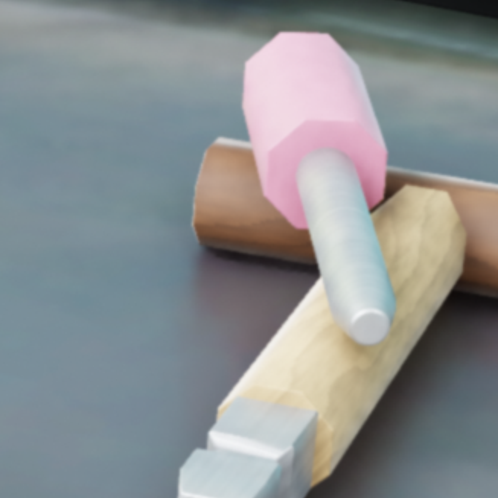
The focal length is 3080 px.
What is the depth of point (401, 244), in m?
0.404
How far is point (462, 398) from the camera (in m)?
0.396
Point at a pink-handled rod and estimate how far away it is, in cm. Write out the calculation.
Position in the image: (308, 107)
Endpoints: (271, 202), (385, 174)
Span in pixels = √((385 − 271)² + (202 − 174)²) = 117 px
Actual span ≈ 1.6 cm
Depth = focal length × actual span / span in pixels = 3080 × 1.6 / 117 = 42.1 cm
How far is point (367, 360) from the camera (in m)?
0.374
